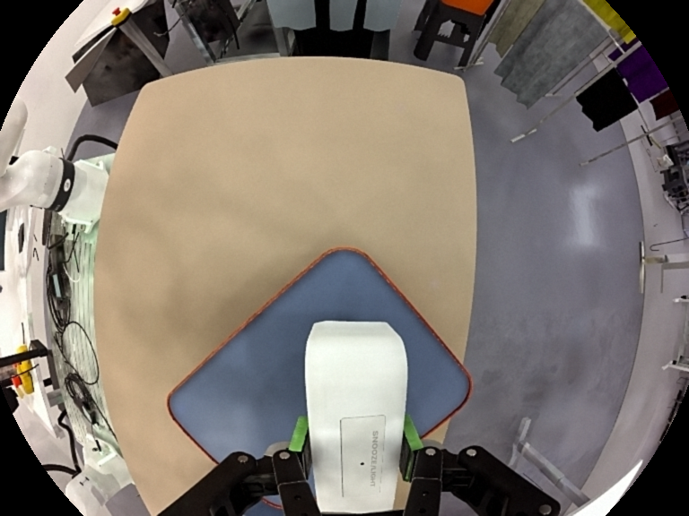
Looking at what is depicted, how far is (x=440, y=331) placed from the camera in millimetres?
281

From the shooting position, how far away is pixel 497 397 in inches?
44.95

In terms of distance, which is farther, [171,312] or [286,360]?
[171,312]

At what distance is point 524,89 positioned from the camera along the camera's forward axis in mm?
990

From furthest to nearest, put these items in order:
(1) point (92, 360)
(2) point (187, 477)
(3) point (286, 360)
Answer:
(1) point (92, 360), (2) point (187, 477), (3) point (286, 360)

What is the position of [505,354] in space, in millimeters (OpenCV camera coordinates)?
(911, 546, 1158)

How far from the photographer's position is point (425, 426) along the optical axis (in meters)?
0.186

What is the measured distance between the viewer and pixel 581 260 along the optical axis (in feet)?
3.917

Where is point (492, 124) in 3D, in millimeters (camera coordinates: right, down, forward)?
(924, -840, 1241)

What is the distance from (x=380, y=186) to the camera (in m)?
0.290

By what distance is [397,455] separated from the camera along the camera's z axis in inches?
4.00

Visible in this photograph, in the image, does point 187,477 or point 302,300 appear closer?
point 302,300

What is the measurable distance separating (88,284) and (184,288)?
0.490 meters

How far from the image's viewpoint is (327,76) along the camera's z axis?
29.9 cm

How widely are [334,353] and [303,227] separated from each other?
0.200 metres

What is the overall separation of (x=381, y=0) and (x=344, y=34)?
22.3 centimetres

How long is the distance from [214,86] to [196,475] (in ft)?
2.123
